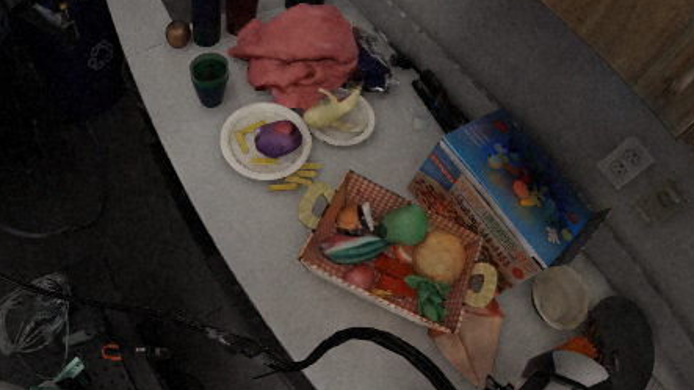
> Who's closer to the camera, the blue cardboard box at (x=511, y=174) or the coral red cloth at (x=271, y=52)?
The blue cardboard box
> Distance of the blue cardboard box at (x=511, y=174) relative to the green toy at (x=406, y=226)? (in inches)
7.8 inches
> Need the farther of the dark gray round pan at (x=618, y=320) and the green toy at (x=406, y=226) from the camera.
The dark gray round pan
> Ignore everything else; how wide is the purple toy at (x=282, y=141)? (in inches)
3.5 inches
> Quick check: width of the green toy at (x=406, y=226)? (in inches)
3.2 inches
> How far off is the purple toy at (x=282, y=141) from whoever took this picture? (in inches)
26.8 inches
